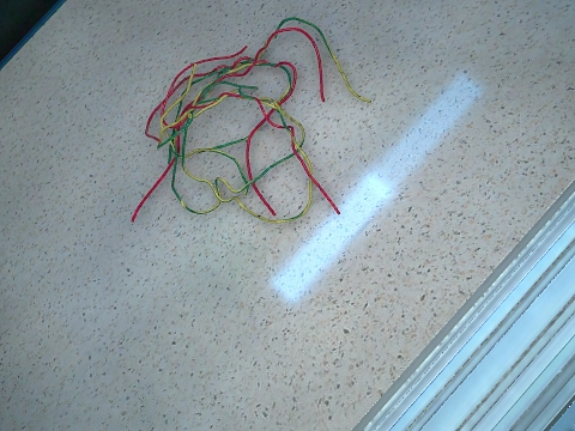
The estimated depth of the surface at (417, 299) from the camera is 647 mm.
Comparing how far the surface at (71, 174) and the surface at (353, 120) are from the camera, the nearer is the surface at (353, 120).
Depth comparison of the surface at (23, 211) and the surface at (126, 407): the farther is the surface at (23, 211).
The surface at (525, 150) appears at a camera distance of 662 mm.
